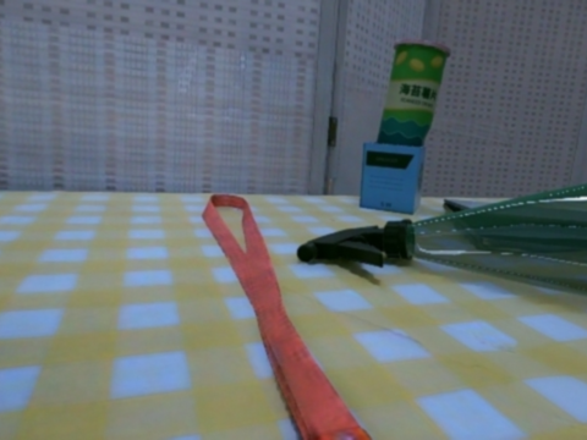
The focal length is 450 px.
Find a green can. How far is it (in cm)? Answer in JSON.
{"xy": [413, 100], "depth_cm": 54.9}
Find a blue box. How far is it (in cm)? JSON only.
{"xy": [396, 165], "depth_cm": 56.0}
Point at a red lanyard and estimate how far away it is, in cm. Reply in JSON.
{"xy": [328, 412], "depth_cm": 15.0}
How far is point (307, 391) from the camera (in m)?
0.162
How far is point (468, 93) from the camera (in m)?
1.163
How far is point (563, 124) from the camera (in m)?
1.213
